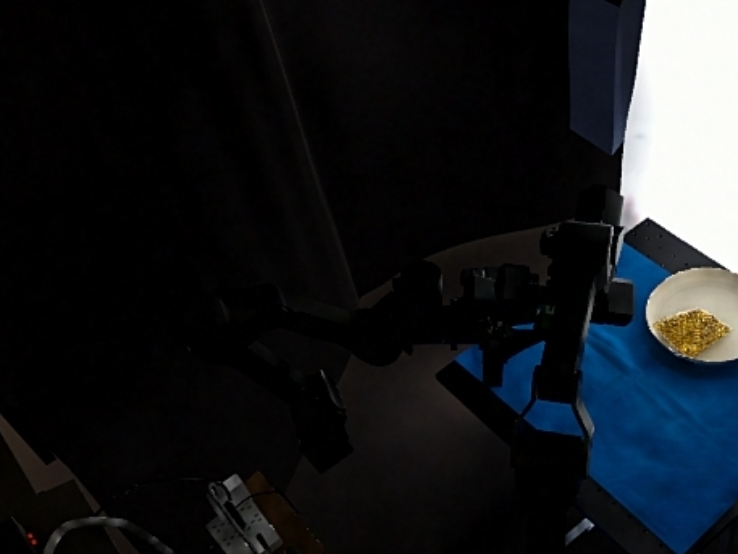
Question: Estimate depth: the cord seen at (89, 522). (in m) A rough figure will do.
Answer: Somewhere near 1.4 meters.

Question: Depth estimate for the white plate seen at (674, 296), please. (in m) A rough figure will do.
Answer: About 1.5 meters from the camera.

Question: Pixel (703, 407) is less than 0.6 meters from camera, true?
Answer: No

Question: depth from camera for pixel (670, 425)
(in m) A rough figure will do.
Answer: Roughly 1.4 meters from the viewpoint.

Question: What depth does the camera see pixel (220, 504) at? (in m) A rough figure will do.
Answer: It's roughly 1.6 meters from the lens.

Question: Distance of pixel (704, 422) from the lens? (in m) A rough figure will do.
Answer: Roughly 1.4 meters.

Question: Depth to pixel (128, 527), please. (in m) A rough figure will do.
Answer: Maybe 1.5 meters.

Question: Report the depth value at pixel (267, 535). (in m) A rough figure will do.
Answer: The depth is 1.7 meters.

